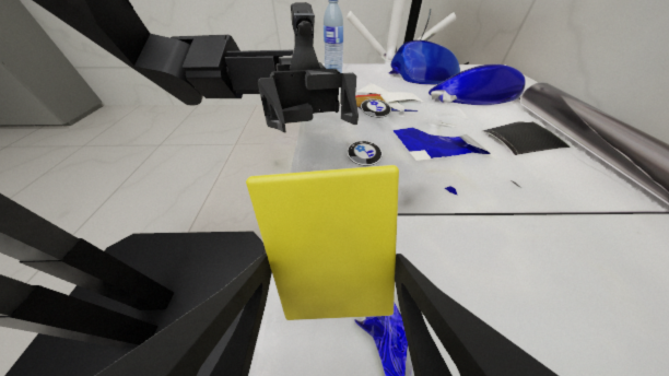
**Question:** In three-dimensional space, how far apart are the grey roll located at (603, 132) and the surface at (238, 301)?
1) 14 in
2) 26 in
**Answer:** 2)

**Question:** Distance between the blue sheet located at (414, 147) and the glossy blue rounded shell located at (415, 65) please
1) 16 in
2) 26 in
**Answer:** 1)

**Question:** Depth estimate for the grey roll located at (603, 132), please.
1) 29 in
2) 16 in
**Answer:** 2)

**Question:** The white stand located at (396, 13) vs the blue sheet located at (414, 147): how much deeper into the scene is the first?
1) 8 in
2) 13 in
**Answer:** 2)

